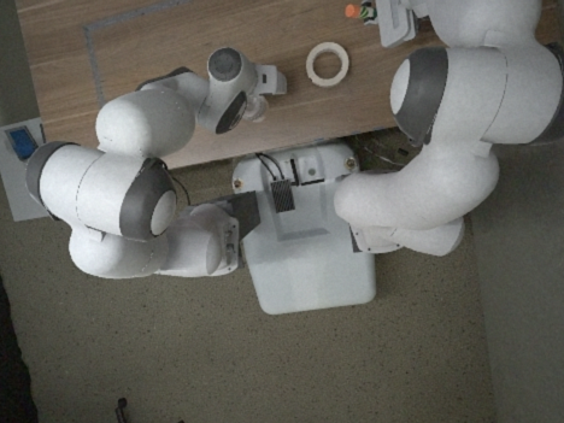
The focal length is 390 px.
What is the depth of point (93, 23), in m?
1.187
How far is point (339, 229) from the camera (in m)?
1.625
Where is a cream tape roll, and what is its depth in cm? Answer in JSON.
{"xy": [321, 50], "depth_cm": 106.5}
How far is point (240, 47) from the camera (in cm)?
112.4
